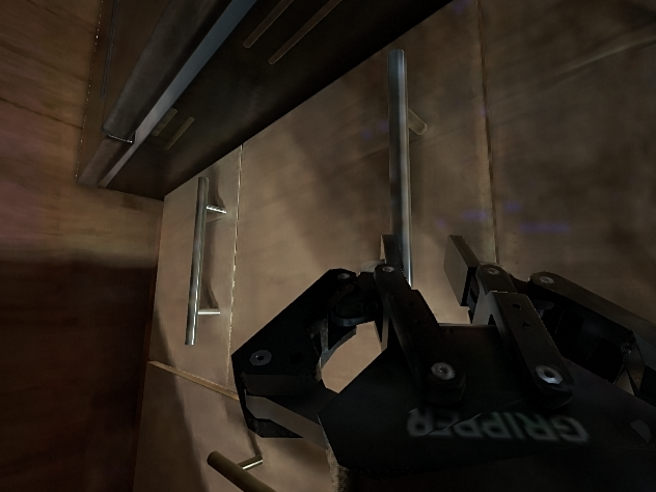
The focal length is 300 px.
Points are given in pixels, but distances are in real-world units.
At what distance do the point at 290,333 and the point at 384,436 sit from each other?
39 mm

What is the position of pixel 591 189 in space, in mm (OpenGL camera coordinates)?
(125, 26, -133)

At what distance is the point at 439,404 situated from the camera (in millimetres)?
69

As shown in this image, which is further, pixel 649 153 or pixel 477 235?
pixel 477 235

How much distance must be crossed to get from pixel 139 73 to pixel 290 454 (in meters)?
0.379

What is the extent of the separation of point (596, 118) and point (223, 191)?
15.70 inches

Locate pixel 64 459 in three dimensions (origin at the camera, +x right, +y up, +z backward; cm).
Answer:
(-44.5, -36.8, -55.0)

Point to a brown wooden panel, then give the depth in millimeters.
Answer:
(203,199), 397 millimeters

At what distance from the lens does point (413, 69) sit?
22.1 centimetres

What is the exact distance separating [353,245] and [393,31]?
0.580 feet

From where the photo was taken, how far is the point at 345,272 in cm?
12.2

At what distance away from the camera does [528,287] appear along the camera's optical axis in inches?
4.40

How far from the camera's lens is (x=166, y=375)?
486 millimetres

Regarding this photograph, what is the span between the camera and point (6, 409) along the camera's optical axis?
0.516m

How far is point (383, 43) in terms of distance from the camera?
26.0 centimetres

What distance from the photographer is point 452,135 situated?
190 millimetres

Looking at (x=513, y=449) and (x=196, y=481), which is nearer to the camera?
(x=513, y=449)

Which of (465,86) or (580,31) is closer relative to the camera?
(580,31)
